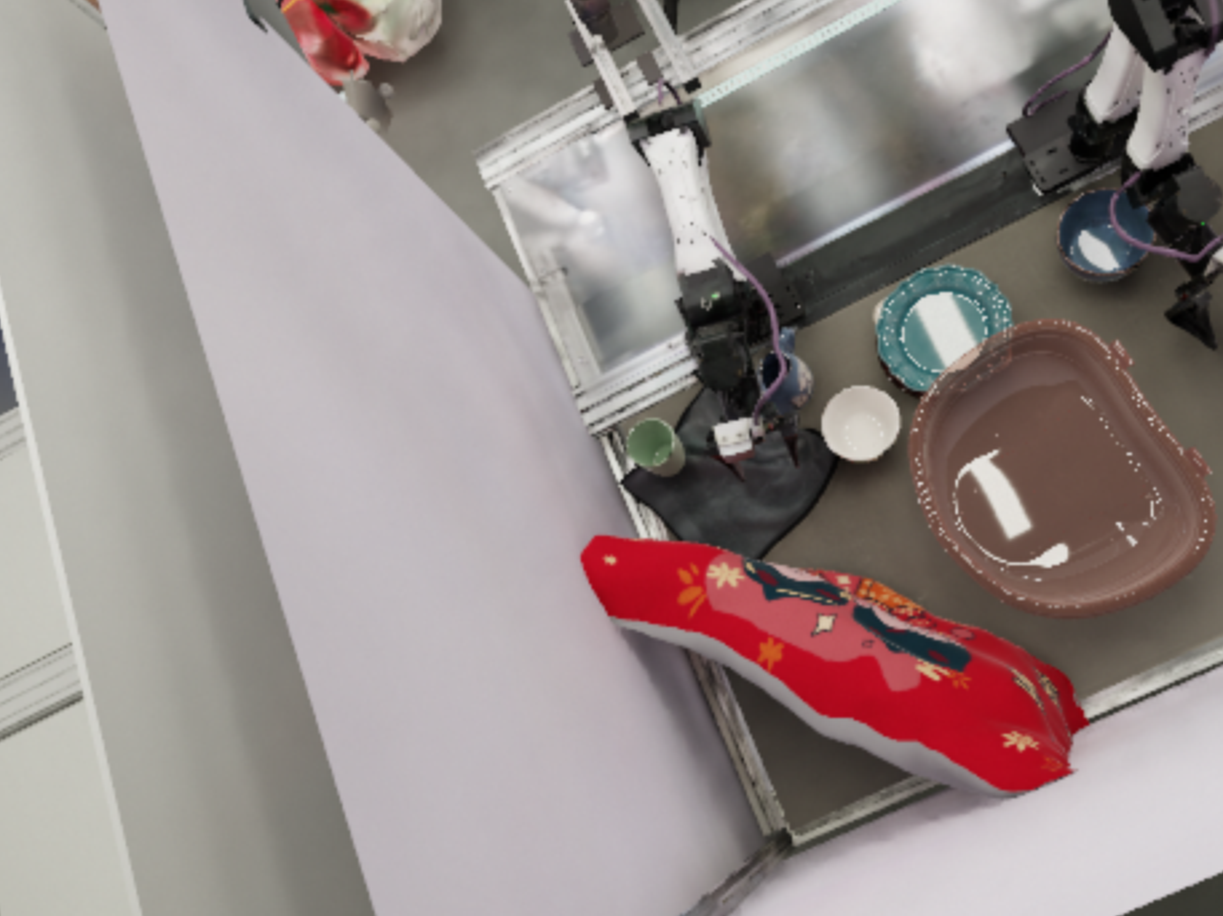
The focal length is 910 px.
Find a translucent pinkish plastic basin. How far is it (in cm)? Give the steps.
Position in the image: (1002, 427)
Opposite edges: (966, 354), (1144, 602)
Size in pixels = √((1144 − 966)² + (602 − 354)²) = 305 px
Actual size ≈ 42.3 cm
Depth = focal length × actual size / size in pixels = 910 × 42.3 / 305 = 126.2 cm
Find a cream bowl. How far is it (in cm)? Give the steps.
Position in the image: (847, 432)
Opposite edges: (821, 424), (899, 424)
Size in pixels = 899 − 821 = 78 px
Actual size ≈ 12.0 cm
Depth = focal length × actual size / size in pixels = 910 × 12.0 / 78 = 140.0 cm
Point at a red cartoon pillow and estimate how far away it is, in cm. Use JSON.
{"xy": [940, 692], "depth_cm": 106.9}
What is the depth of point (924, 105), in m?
1.528
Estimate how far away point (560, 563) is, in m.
1.082
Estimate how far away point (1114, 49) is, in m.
1.173
